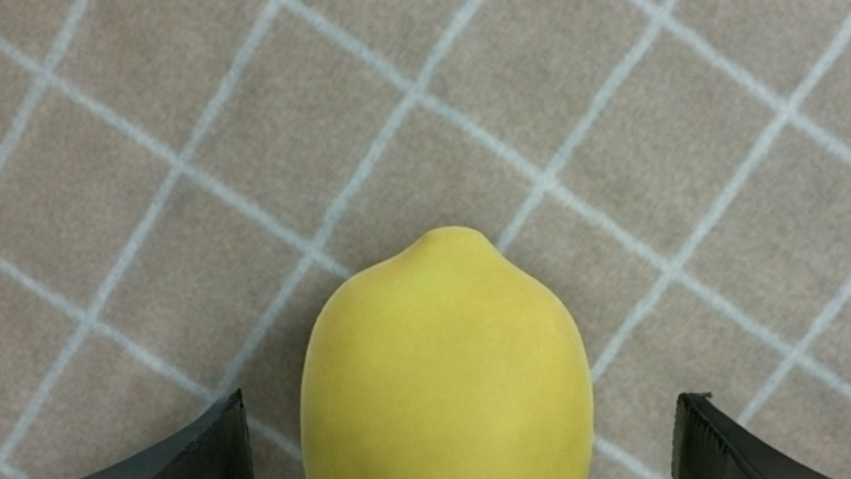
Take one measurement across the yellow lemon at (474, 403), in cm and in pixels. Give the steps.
True span ~ 6.1 cm
Edge pixels: (301, 405), (592, 403)
Span in the image = sqrt((592 - 301)**2 + (405 - 403)**2) = 291 px
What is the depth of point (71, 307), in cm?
22.7
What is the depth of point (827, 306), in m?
0.225
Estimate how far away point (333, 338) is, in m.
0.180
